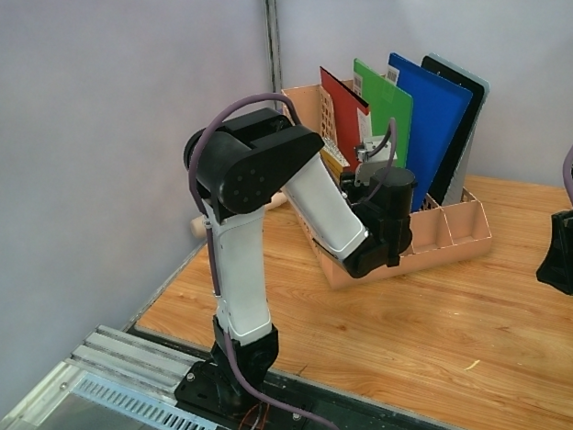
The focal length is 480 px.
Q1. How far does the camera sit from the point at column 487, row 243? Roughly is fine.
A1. Roughly 37 in.

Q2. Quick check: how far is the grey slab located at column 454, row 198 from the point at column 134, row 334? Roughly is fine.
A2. Roughly 27 in in a straight line.

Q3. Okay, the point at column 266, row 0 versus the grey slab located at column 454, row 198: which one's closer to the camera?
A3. The grey slab located at column 454, row 198 is closest.

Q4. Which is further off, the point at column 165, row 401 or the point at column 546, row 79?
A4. The point at column 546, row 79, I'd say.

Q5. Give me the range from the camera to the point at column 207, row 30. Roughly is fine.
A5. Around 39 in.

